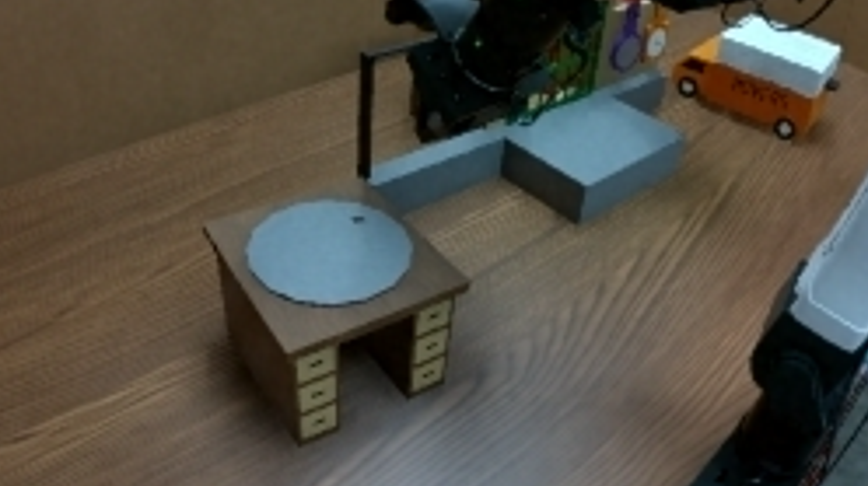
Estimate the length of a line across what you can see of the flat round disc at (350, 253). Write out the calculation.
Physical size ≈ 12.2 cm
Opposite edges: (245, 253), (413, 253)
Size in pixels = 413 - 245 = 168 px
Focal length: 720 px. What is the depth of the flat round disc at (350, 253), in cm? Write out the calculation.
Depth = focal length · physical size / size in pixels = 720 · 12.2 / 168 = 52.3 cm
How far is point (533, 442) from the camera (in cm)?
51.0
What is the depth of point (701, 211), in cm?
79.2
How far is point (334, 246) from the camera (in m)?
0.521
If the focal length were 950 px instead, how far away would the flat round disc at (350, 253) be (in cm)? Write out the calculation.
Depth = focal length · physical size / size in pixels = 950 · 12.2 / 168 = 69.0 cm
